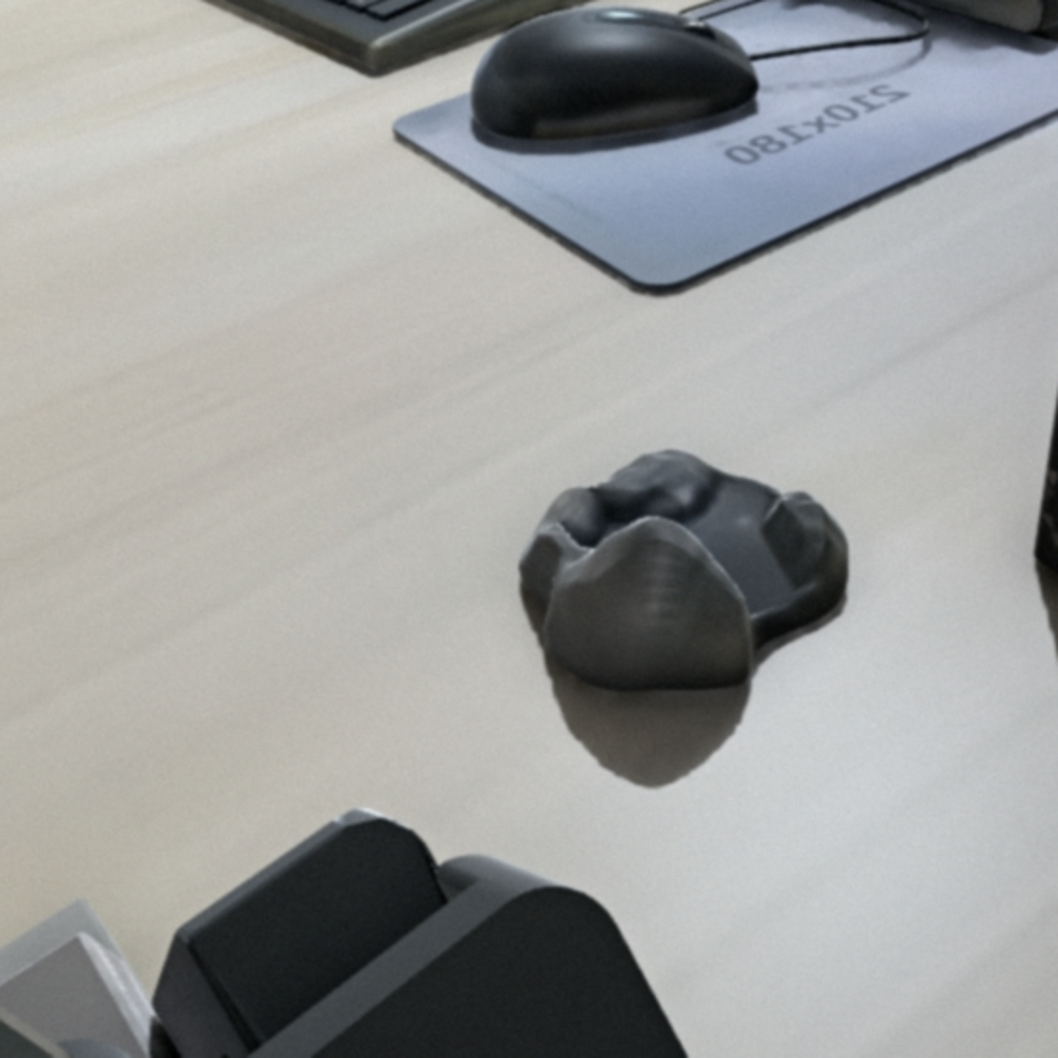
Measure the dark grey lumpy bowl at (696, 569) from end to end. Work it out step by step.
Physical size ≈ 6.4 cm
Opposite edges: (545, 636), (825, 507)
Size in pixels = √((825 − 545)² + (636 − 507)²) = 308 px
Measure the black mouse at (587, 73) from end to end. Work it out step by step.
Physical size ≈ 9.9 cm
Opposite edges: (471, 86), (746, 56)
Size in pixels = √((746 − 471)² + (86 − 56)²) = 277 px
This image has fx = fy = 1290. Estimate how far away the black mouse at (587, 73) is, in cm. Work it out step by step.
Depth = focal length × physical size ÷ size in pixels = 1290 × 9.9 ÷ 277 = 46.1 cm
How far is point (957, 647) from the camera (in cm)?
24.7
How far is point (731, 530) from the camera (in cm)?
27.6
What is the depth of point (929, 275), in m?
0.358
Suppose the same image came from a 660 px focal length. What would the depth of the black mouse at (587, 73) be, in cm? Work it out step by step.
Depth = focal length × physical size ÷ size in pixels = 660 × 9.9 ÷ 277 = 23.6 cm
